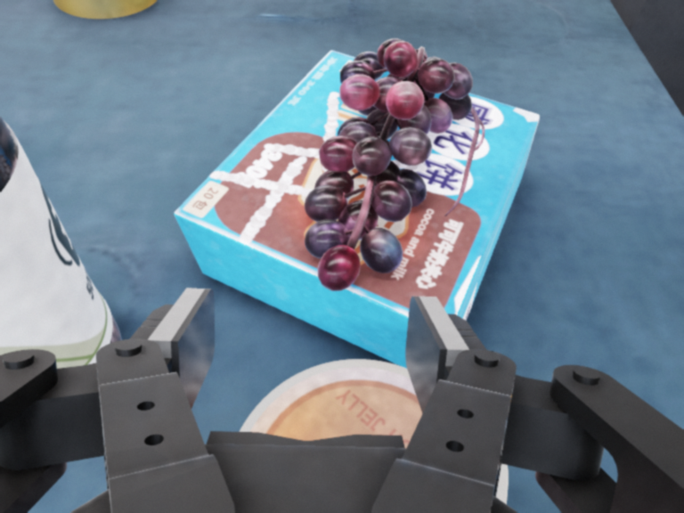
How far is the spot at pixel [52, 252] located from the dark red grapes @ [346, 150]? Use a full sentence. The spot at pixel [52, 252] and the dark red grapes @ [346, 150] are 12.5 centimetres apart.
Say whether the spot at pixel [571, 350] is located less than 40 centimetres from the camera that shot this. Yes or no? yes
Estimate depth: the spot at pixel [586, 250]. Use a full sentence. From where the picture was taken, the spot at pixel [586, 250] is about 31.7 centimetres away.
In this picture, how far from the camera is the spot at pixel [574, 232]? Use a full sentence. The distance between the camera and the spot at pixel [574, 232] comes out to 32.5 centimetres.
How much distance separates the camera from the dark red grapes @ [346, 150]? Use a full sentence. In this image, the depth of the dark red grapes @ [346, 150] is roughly 24.4 centimetres.
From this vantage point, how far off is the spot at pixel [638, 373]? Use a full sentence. The spot at pixel [638, 373] appears at a camera distance of 26.9 centimetres.
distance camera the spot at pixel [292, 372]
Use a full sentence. The camera is separated from the spot at pixel [292, 372] by 26.0 centimetres.
